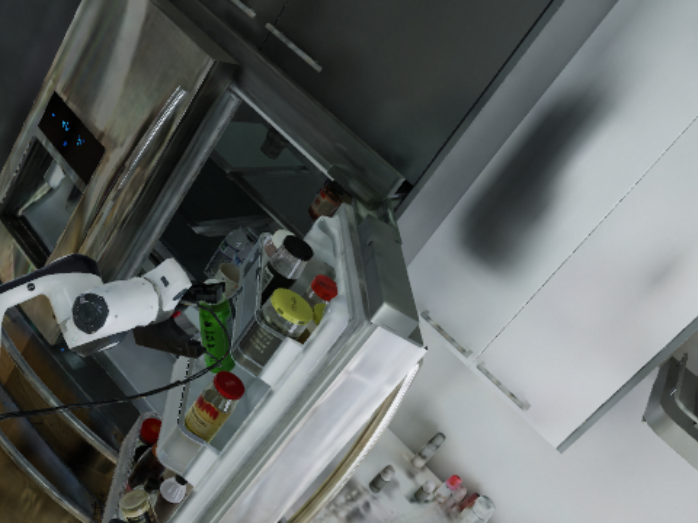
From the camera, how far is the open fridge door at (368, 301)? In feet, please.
The open fridge door at (368, 301) sits about 4.2 feet away.

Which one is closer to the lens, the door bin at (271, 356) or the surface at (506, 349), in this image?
The closer one is the door bin at (271, 356).

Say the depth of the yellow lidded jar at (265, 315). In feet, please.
Somewhere near 4.3 feet.

